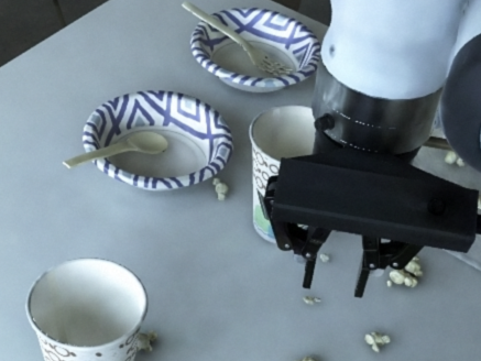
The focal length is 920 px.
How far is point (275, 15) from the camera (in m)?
1.103
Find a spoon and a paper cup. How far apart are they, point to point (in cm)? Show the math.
Spoon: pixel (156, 144), depth ≈ 97.7 cm
Paper cup: pixel (70, 320), depth ≈ 74.6 cm
Offset in the image plane ≈ 18.8 cm
Depth offset = 97.7 − 74.6 = 23.1 cm
Straight-line distance = √(offset in the image plane² + depth offset²) = √(18.8² + 23.1²) = 29.8 cm
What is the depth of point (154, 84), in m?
1.050
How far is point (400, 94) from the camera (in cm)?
59.0
